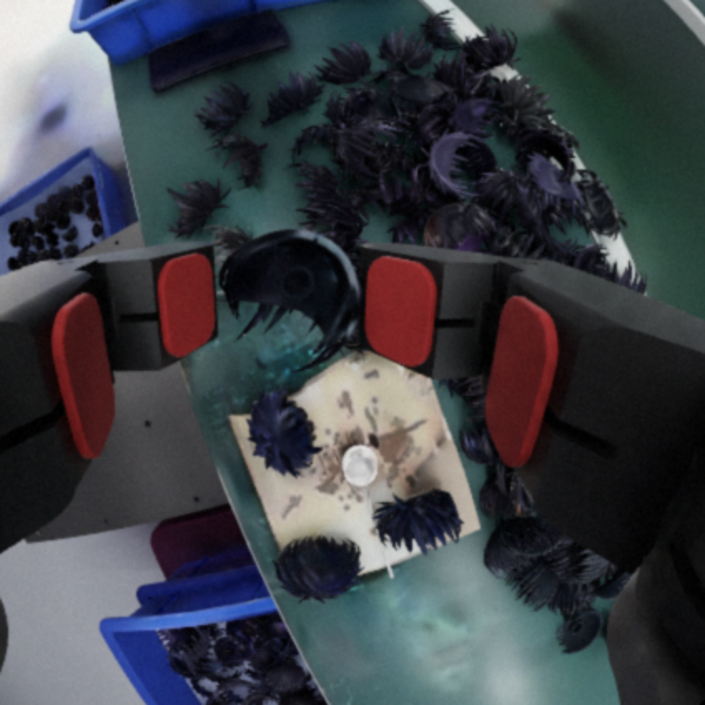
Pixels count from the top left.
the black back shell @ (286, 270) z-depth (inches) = 6
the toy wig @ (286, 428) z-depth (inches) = 10
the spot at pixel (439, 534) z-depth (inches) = 9
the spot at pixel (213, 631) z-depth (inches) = 16
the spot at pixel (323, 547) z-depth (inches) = 10
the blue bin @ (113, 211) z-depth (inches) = 37
